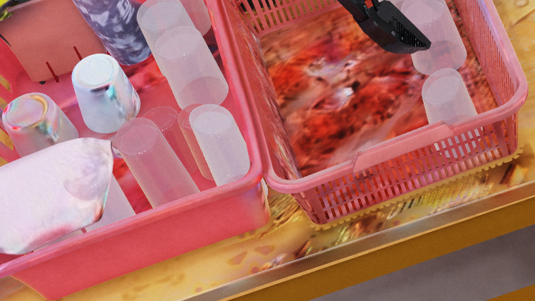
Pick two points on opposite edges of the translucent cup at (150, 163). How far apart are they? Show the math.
Actual size ≈ 5.3 cm
Opposite edges: (133, 174), (173, 150)
Size in pixels = √((173 − 133)² + (174 − 150)²) = 47 px
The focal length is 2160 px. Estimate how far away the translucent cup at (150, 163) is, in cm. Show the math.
Distance from the camera = focal length × actual size / size in pixels = 2160 × 5.3 / 47 = 243.6 cm
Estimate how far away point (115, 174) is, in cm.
258.1
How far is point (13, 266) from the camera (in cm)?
237.3
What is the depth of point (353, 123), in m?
2.54
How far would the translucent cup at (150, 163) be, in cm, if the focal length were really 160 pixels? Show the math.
Distance from the camera = focal length × actual size / size in pixels = 160 × 5.3 / 47 = 18.0 cm
